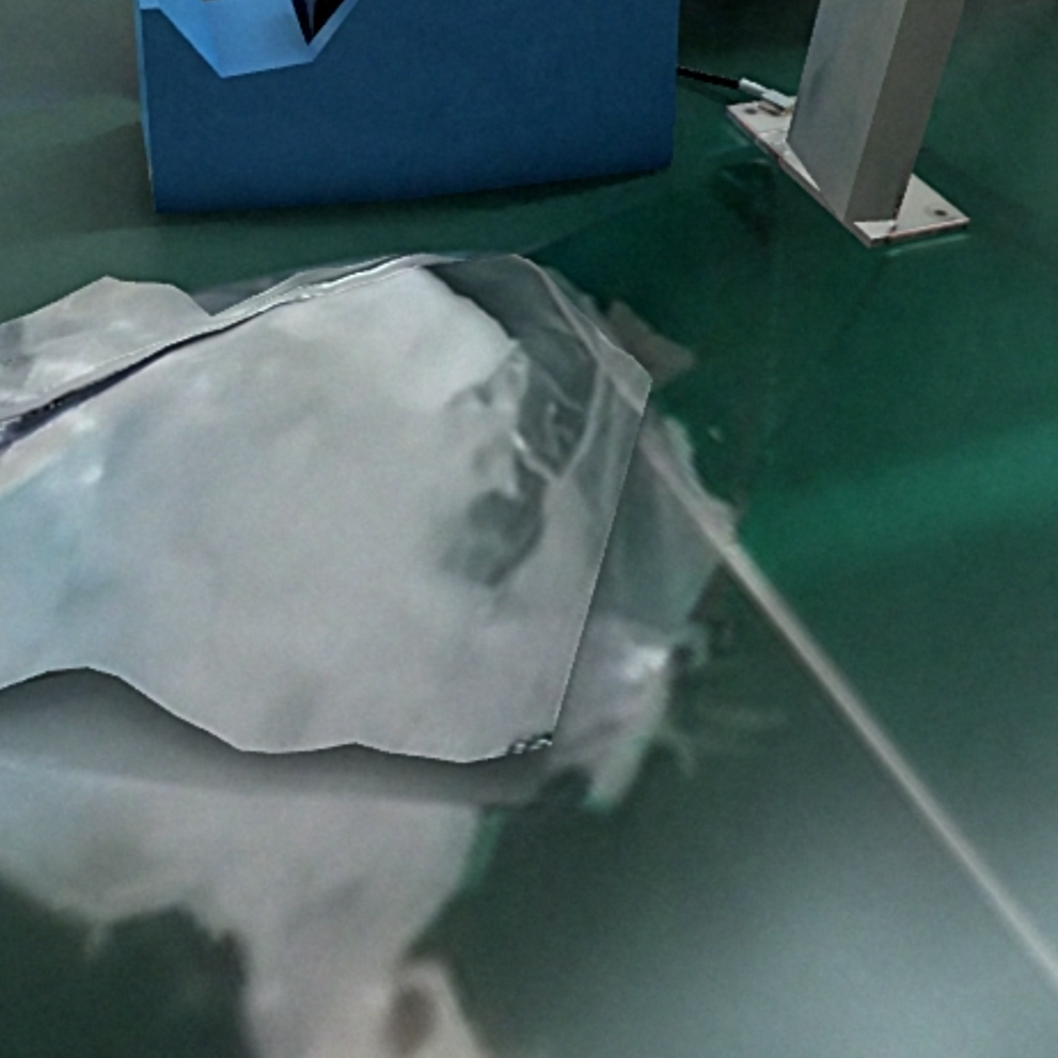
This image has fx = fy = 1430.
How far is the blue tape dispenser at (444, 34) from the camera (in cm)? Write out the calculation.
Physical span ≈ 18.5 cm
Opposite edges: (137, 71), (679, 6)
Apparent span = √((679 - 137)² + (71 - 6)²) = 546 px
Depth = focal length · physical span / apparent span = 1430 · 18.5 / 546 = 48.5 cm
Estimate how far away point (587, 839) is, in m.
0.309
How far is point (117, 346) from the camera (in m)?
0.419
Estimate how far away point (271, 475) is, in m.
0.369
